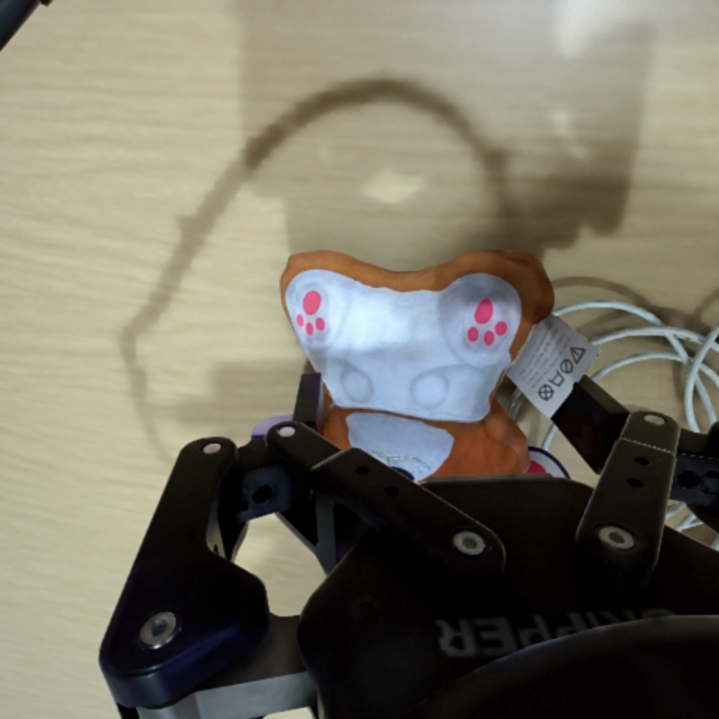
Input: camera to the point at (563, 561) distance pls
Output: 77 mm
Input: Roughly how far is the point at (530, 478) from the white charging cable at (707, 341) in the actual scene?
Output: 142 mm
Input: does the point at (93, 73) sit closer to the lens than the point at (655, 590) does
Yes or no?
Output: no
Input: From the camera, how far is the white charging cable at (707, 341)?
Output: 182 mm
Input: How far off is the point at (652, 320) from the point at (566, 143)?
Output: 84 mm
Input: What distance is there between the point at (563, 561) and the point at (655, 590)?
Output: 14 mm
